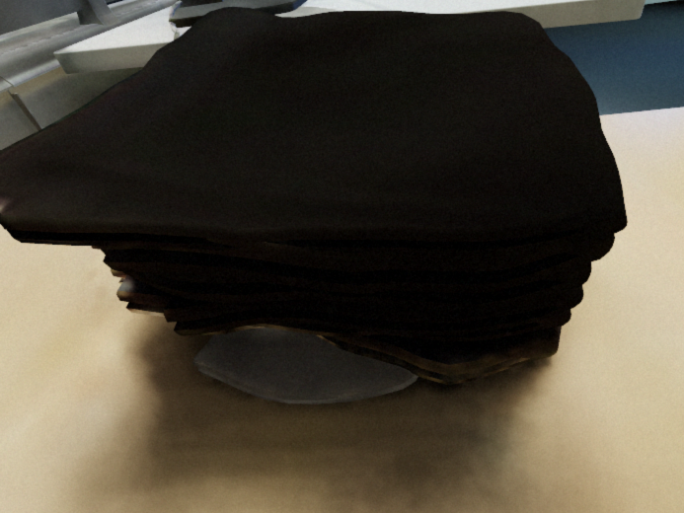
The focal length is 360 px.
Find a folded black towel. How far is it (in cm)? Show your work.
Position in the image: (399, 320)
Edge pixels: (164, 318), (569, 309)
Size in pixels = √((569 − 164)² + (318 − 309)²) = 405 px
Real size ≈ 13.5 cm
Distance from the camera = focal length × real size / size in pixels = 360 × 13.5 / 405 = 12.0 cm
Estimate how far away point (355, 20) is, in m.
0.189
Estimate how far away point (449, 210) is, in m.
0.084
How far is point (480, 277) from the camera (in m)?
0.092
